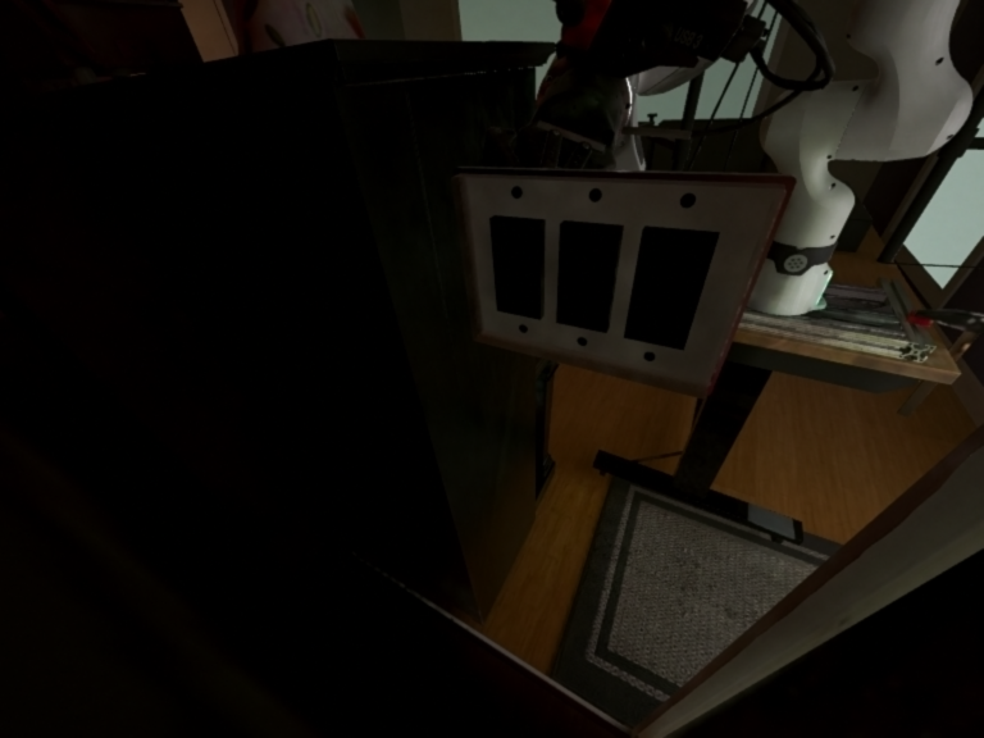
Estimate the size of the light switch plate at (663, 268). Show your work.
True size ≈ 17.7 cm
Edge pixels: (465, 280), (754, 286)
Size in the image = √((754 - 465)² + (286 - 280)²) = 289 px
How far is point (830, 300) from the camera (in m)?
0.852
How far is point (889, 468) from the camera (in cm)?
137.6
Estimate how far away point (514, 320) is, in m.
0.276
